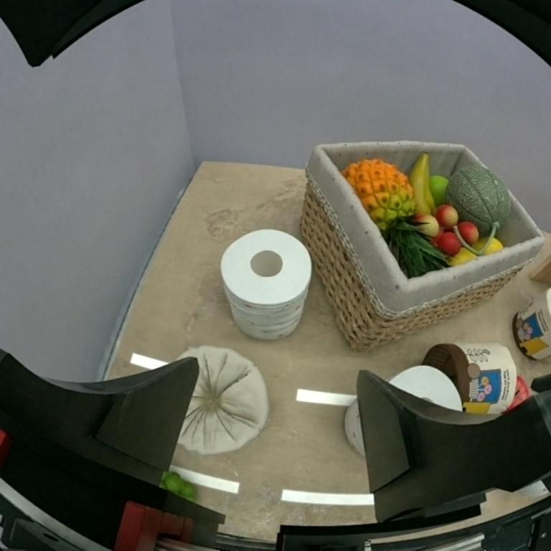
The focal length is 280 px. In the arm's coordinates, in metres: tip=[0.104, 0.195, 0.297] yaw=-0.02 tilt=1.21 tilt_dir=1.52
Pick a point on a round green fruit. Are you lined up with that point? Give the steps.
Round green fruit: pixel (491, 201)
Spot straight below the gripper: (272, 406)
Gap right in the picture ≈ 0.301 m
Gap up in the picture ≈ 0.247 m
Picture right, in the arm's axes = (cos(yaw), sin(yaw)) = (cos(-0.02), sin(-0.02)) = (1.000, -0.020)
Picture up, in the arm's axes = (-sin(yaw), cos(yaw)) = (0.020, 1.000)
Move = gap right × picture right + gap up × picture up = 0.301 × (1.000, -0.020) + 0.247 × (0.020, 1.000) = (0.306, 0.241) m
New position = tip + move = (0.104, 0.195) + (0.306, 0.241) = (0.410, 0.436) m
Distance to move = √(0.306² + 0.241²) = 0.390 m
Lined up (within 0.02 m)? 0.390 ≥ 0.02, so no
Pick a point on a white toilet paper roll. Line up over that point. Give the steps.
White toilet paper roll: pixel (262, 271)
Spot straight below the gripper: (272, 406)
Gap right in the picture ≈ -0.027 m
Gap up in the picture ≈ 0.167 m
Picture right, in the arm's axes = (cos(yaw), sin(yaw)) = (cos(-0.02), sin(-0.02)) = (1.000, -0.020)
Picture up, in the arm's axes = (-sin(yaw), cos(yaw)) = (0.020, 1.000)
Move = gap right × picture right + gap up × picture up = -0.027 × (1.000, -0.020) + 0.167 × (0.020, 1.000) = (-0.024, 0.168) m
New position = tip + move = (0.104, 0.195) + (-0.024, 0.168) = (0.080, 0.363) m
Distance to move = √((-0.024)² + 0.168²) = 0.170 m
Lined up before moving (within 0.02 m)? 0.170 ≥ 0.02, so no
